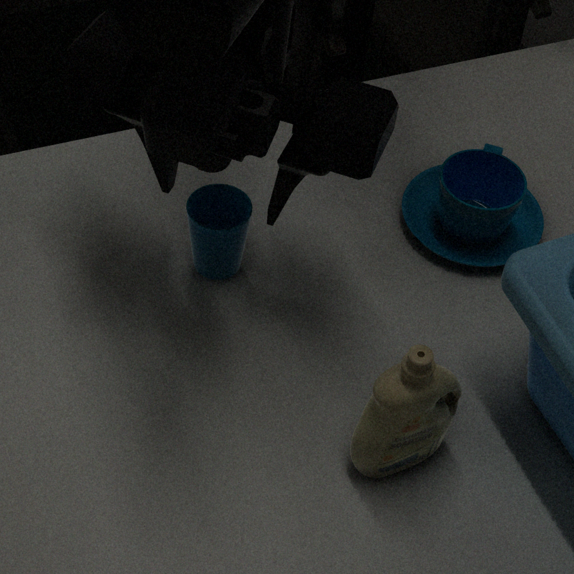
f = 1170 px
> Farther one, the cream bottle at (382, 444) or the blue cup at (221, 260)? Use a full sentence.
Comparing how far the cream bottle at (382, 444) and the blue cup at (221, 260) are from the camera, the farther is the blue cup.
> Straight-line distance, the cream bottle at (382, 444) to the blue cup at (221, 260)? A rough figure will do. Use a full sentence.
The segment joining the cream bottle at (382, 444) and the blue cup at (221, 260) has a length of 17 cm.
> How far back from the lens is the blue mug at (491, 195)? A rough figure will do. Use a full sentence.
The blue mug at (491, 195) sits 81 cm from the camera.
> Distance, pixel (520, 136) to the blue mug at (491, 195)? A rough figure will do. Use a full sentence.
Going straight from pixel (520, 136) to the blue mug at (491, 195) covers 9 cm.
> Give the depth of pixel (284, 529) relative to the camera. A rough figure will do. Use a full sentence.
Seen from the camera, pixel (284, 529) lies at a depth of 65 cm.
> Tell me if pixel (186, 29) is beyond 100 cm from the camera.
nope
